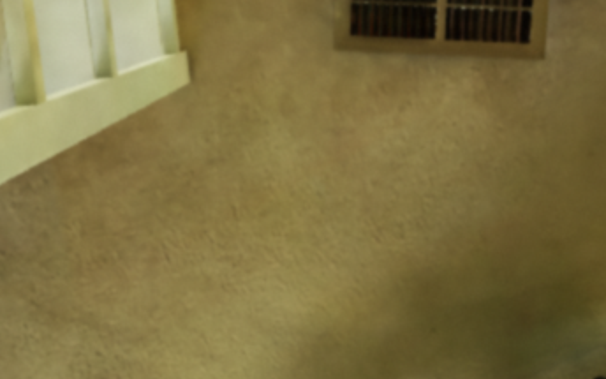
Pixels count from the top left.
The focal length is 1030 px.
How far is point (277, 180) from me, looking through this camera? Tell me briefly.
Answer: Point (277, 180) sits about 4.7 feet away.
Tell which is farther away: point (32, 117) or point (504, 314). Tell me briefly.
Answer: It would be point (504, 314).
Distance of point (273, 2) from the lens? Tell me briefly.
Answer: 4.5 feet, roughly.
Tell me the distance between point (273, 2) and point (6, 270). Tell me briefly.
Answer: 1.8 feet
How far off is point (6, 270) from whoever took this picture? Tell me briefly.
Answer: Estimated at 4.9 feet.
camera to point (280, 89) distance pls
Tell me briefly.
Answer: Somewhere near 4.6 feet.
Please report the distance between the lens and point (393, 182). Tell me briefly.
Answer: It's about 4.6 feet away.
